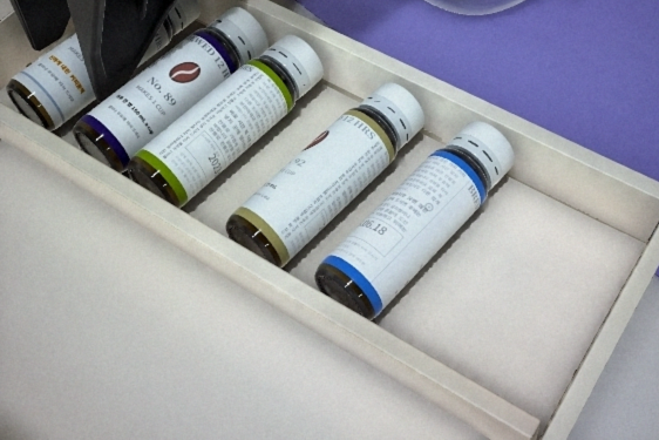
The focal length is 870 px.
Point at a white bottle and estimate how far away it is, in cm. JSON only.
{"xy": [385, 261], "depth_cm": 26.4}
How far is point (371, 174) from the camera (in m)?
0.295
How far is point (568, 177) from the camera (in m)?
0.291
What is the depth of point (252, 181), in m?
0.313
